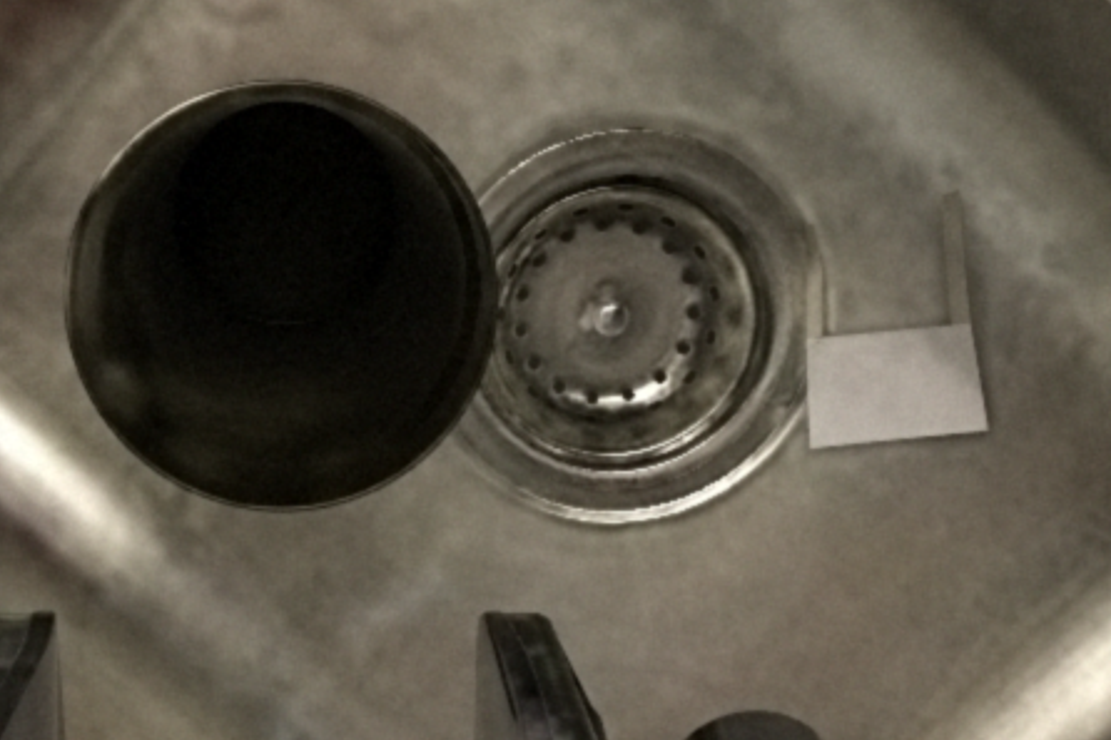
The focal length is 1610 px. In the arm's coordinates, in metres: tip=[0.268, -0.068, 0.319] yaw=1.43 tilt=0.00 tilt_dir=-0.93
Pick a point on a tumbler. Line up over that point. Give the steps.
Tumbler: pixel (290, 232)
Going straight down, the gripper lands at: (309, 245)
Gap right in the image ≈ -0.006 m
Gap up in the image ≈ 0.004 m
Image right, in the arm's axes = (cos(yaw), sin(yaw)) = (cos(1.43), sin(1.43)) = (0.140, 0.990)
Image up, in the arm's axes = (-sin(yaw), cos(yaw)) = (-0.990, 0.140)
Move = gap right × image right + gap up × image up = -0.006 × (0.140, 0.990) + 0.004 × (-0.990, 0.140) = (-0.005, -0.005) m
Goal = tip + move = (0.268, -0.068) + (-0.005, -0.005) = (0.263, -0.073) m
Length of the move = √((-0.005)² + (-0.005)²) = 0.007 m
Lined up already (within 0.02 m)? 0.007 < 0.02, so yes
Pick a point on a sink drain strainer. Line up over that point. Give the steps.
Sink drain strainer: pixel (581, 330)
Going straight down, the gripper lands at: (309, 245)
Gap right in the image ≈ 0.082 m
Gap up in the image ≈ -0.031 m
Image right, in the arm's axes = (cos(yaw), sin(yaw)) = (cos(1.43), sin(1.43)) = (0.140, 0.990)
Image up, in the arm's axes = (-sin(yaw), cos(yaw)) = (-0.990, 0.140)
Move = gap right × image right + gap up × image up = 0.082 × (0.140, 0.990) + (-0.031) × (-0.990, 0.140) = (0.042, 0.077) m
Goal = tip + move = (0.268, -0.068) + (0.042, 0.077) = (0.310, 0.009) m
Length of the move = √(0.042² + 0.077²) = 0.088 m
Lined up already (within 0.02 m)? 0.088 ≥ 0.02, so no
